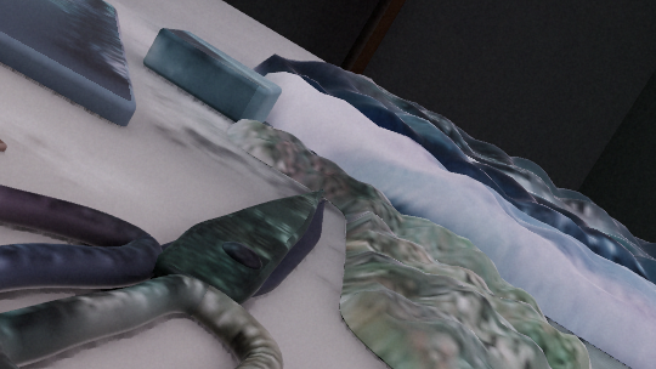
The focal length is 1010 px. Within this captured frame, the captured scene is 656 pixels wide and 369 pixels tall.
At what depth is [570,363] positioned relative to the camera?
371 mm

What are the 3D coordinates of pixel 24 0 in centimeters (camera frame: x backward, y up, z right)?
(-42.5, 7.9, -13.0)

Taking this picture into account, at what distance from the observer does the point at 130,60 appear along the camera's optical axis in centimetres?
49.0

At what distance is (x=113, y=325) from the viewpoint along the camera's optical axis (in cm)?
20.2

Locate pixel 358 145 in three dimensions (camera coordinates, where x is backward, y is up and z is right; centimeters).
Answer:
(-53.2, 2.1, 1.6)

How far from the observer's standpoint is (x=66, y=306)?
0.617 ft

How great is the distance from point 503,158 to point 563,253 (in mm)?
252

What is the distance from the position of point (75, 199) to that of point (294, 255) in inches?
3.11

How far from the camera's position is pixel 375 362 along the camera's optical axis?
0.934 ft

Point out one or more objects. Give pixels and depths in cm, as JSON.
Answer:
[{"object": "small box", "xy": [232, 89], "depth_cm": 48.5}, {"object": "pale green rag", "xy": [495, 342], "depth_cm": 32.6}]

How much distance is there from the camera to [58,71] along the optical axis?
35.2 centimetres

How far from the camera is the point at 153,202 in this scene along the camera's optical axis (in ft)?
0.996

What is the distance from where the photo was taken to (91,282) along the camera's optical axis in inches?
8.56
